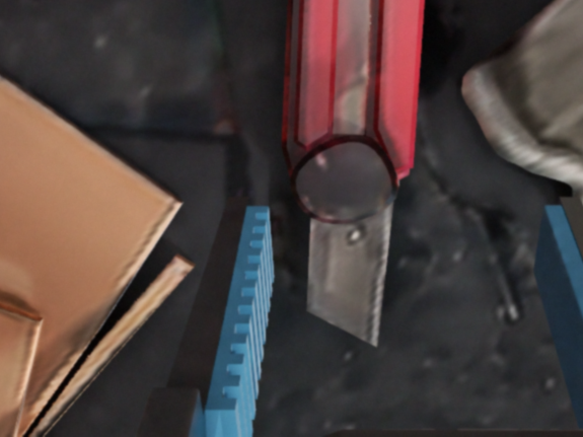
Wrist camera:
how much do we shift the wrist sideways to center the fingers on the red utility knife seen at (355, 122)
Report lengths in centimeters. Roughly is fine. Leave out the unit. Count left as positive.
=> +1
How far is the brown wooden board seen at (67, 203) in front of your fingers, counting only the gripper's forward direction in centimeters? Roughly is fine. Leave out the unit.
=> 7
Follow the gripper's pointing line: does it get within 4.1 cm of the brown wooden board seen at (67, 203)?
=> Nope
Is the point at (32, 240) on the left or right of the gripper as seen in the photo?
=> left
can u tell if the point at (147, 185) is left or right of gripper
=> left
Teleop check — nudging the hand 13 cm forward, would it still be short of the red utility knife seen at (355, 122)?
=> Nope
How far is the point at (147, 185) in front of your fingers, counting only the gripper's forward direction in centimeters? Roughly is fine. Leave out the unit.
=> 7
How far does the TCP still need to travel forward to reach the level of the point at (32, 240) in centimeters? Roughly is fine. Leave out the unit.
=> 6
